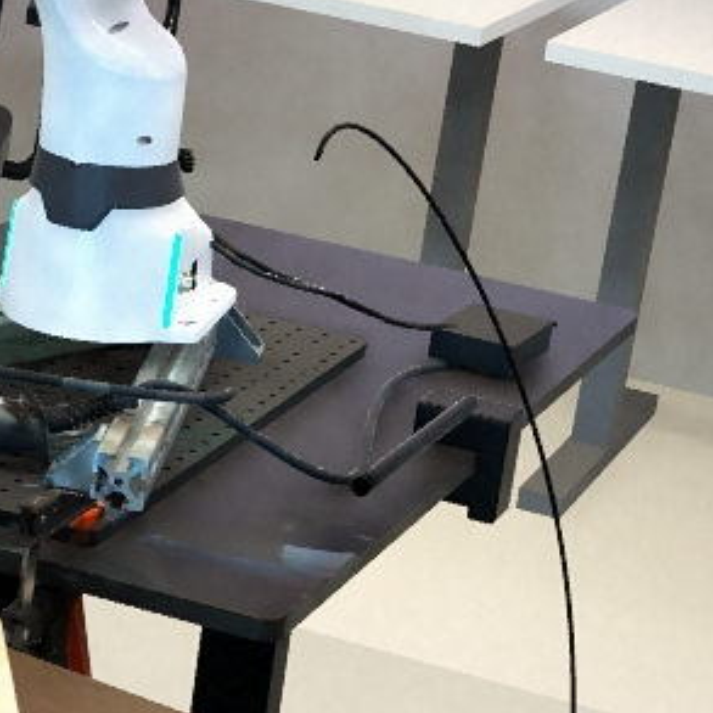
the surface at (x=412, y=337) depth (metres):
2.67
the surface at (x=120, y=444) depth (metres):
2.10
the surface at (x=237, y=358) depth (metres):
2.47
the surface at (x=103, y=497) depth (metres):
2.08
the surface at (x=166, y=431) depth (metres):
2.17
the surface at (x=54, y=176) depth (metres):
2.25
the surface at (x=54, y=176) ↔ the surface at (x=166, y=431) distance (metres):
0.23
